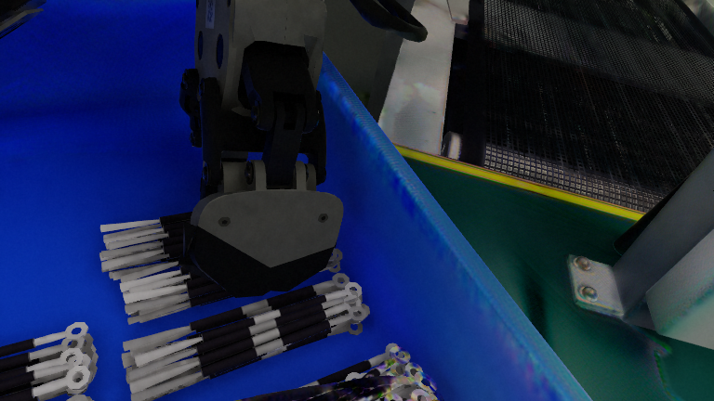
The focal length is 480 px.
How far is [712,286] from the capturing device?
219mm

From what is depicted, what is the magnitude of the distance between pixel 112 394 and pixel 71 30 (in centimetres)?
22.1

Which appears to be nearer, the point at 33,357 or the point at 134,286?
the point at 33,357

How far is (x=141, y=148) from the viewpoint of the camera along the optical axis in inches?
11.98

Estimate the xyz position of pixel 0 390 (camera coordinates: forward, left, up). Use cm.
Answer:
(18.0, 13.4, -7.1)

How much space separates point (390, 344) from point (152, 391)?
99 mm

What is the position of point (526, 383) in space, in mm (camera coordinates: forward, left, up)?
(168, -59, -64)

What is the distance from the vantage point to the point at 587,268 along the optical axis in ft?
1.00

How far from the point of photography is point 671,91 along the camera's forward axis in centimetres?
57.7

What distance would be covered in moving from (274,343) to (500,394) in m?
0.10

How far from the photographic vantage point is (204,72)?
0.21m

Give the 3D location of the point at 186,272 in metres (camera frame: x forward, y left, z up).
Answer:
(0.233, 0.083, -0.035)

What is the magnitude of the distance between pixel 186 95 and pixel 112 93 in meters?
0.14

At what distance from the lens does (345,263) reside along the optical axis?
10.37 inches

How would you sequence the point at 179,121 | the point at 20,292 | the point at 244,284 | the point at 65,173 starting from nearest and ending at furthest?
the point at 244,284
the point at 20,292
the point at 65,173
the point at 179,121

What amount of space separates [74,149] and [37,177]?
2.9 cm

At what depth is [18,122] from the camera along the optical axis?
0.30 metres

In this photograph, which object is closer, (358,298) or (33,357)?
(33,357)

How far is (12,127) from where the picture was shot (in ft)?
0.97

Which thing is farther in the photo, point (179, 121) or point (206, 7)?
point (179, 121)

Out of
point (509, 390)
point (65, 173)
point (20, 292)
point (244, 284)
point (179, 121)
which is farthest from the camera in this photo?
point (179, 121)

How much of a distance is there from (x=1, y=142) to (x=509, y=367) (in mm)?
305

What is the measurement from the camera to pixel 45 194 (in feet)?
0.87
